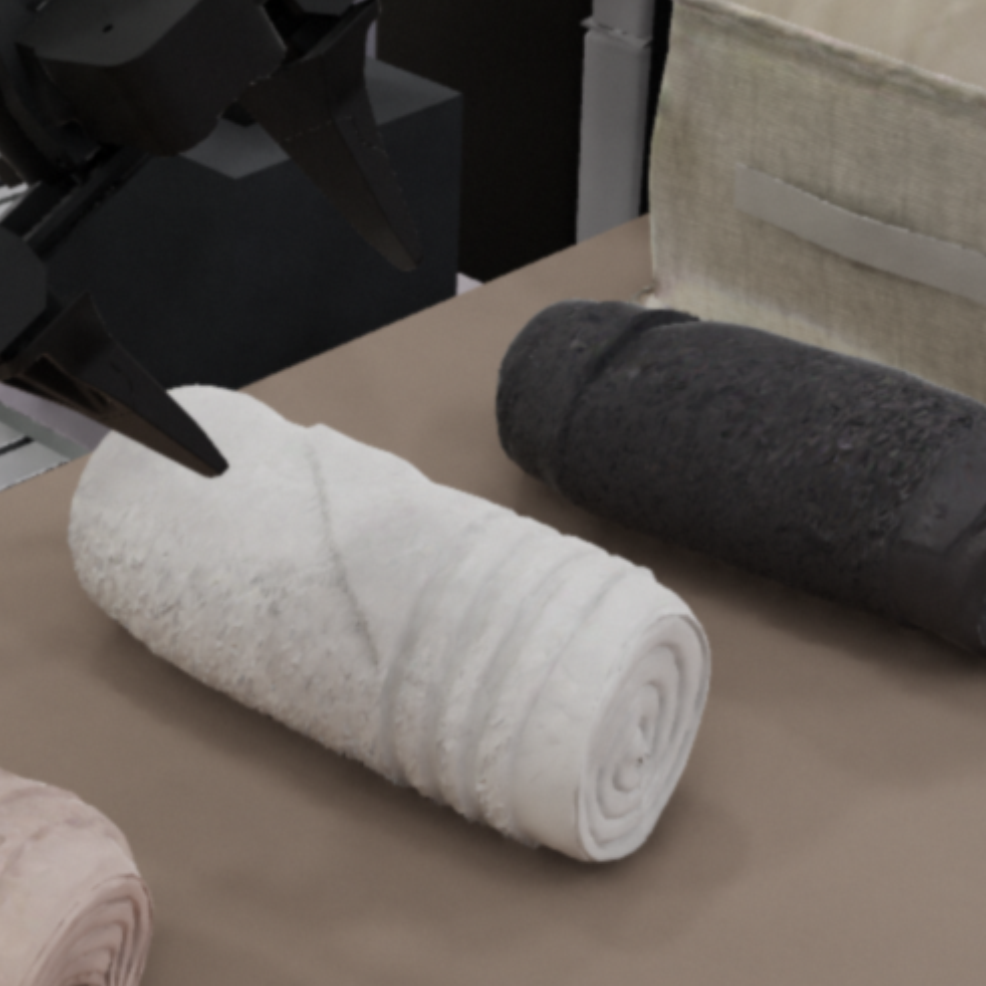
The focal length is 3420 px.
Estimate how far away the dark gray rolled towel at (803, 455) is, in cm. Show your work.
Actual size ≈ 7.9 cm
Edge pixels: (760, 575), (840, 353)
Size in the image = √((840 − 760)² + (575 − 353)²) = 236 px
Distance = focal length × actual size / size in the image = 3420 × 7.9 / 236 = 114.5 cm
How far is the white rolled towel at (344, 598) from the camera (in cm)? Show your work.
Actual size ≈ 21.1 cm
Edge pixels: (80, 480), (688, 753)
Size in the image = √((688 − 80)² + (753 − 480)²) = 666 px
Distance = focal length × actual size / size in the image = 3420 × 21.1 / 666 = 108.4 cm
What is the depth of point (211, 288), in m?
1.490
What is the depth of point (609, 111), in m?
2.922
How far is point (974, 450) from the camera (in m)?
1.089
